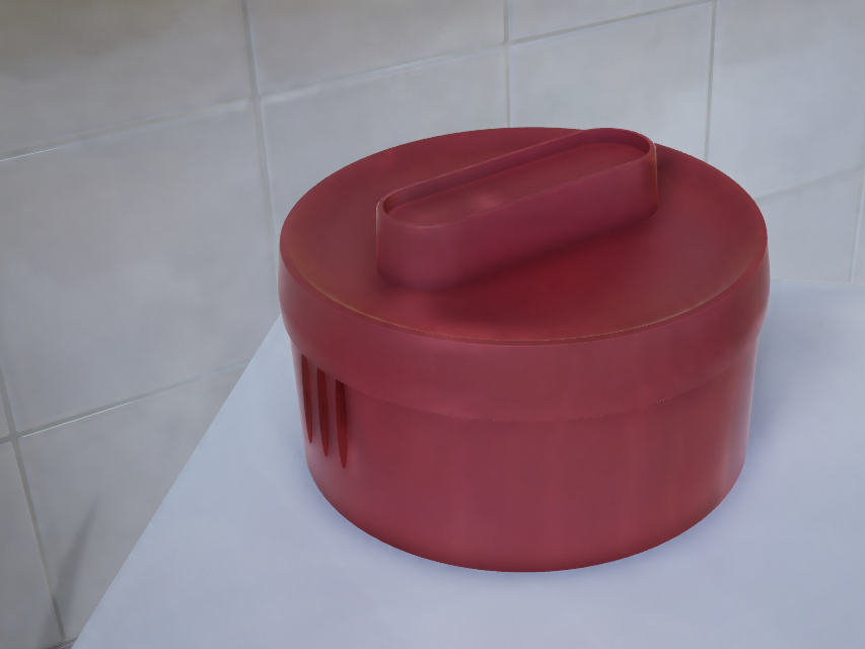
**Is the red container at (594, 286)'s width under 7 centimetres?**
nope

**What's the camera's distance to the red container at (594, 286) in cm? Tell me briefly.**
The camera sees the red container at (594, 286) at a depth of 30.4 centimetres.

